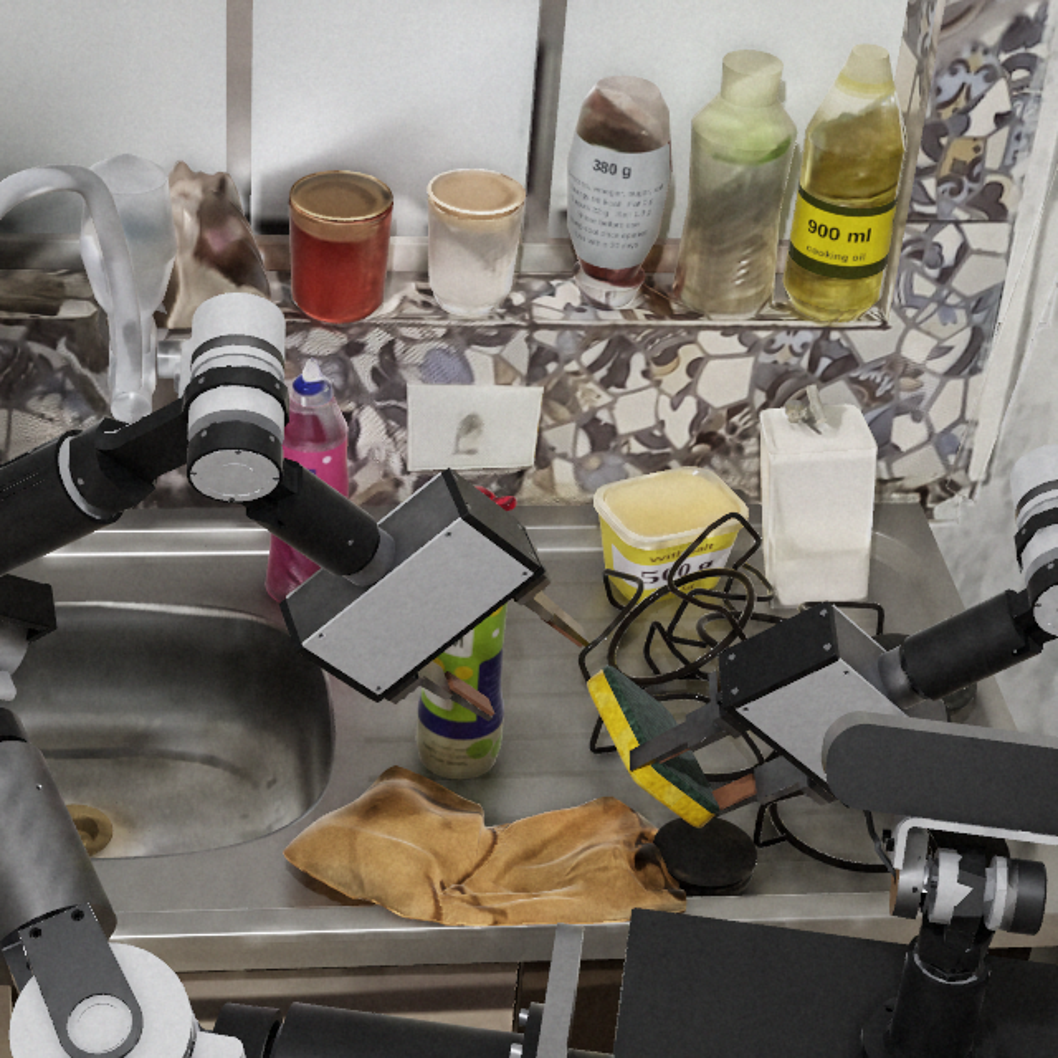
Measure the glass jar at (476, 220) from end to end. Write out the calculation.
Actual size ≈ 12.3 cm
Edge pixels: (476, 168), (476, 315)
Size in the image = 315 − 168 = 147 px
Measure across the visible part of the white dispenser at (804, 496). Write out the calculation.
Actual size ≈ 9.6 cm
Edge pixels: (762, 496), (874, 496)
Size in the image = 874 − 762 = 112 px
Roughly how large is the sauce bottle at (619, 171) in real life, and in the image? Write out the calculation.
Actual size ≈ 19.8 cm
Edge pixels: (619, 76), (619, 307)
Size in the image = 307 − 76 = 231 px
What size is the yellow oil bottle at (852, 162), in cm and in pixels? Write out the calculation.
Actual size ≈ 22.1 cm
Edge pixels: (826, 320), (868, 69)
Size in the image = √((868 − 826)² + (320 − 69)²) = 254 px
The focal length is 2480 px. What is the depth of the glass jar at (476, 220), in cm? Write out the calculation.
Depth = focal length × actual size / size in the image = 2480 × 12.3 / 147 = 207.5 cm
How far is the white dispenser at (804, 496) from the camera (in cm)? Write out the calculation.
Depth = focal length × actual size / size in the image = 2480 × 9.6 / 112 = 212.6 cm
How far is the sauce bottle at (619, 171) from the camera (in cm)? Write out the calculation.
Depth = focal length × actual size / size in the image = 2480 × 19.8 / 231 = 212.6 cm
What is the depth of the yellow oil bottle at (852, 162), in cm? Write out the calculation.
Depth = focal length × actual size / size in the image = 2480 × 22.1 / 254 = 215.8 cm
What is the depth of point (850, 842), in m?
1.890
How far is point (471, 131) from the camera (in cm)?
208.8
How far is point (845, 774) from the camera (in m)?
1.225
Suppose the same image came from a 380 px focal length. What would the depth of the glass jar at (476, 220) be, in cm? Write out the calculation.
Depth = focal length × actual size / size in the image = 380 × 12.3 / 147 = 31.8 cm
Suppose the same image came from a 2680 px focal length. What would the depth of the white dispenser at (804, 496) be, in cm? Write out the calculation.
Depth = focal length × actual size / size in the image = 2680 × 9.6 / 112 = 229.7 cm
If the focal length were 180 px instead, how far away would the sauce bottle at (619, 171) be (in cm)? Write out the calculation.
Depth = focal length × actual size / size in the image = 180 × 19.8 / 231 = 15.4 cm
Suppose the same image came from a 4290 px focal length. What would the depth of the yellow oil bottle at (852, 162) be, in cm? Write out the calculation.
Depth = focal length × actual size / size in the image = 4290 × 22.1 / 254 = 373.3 cm
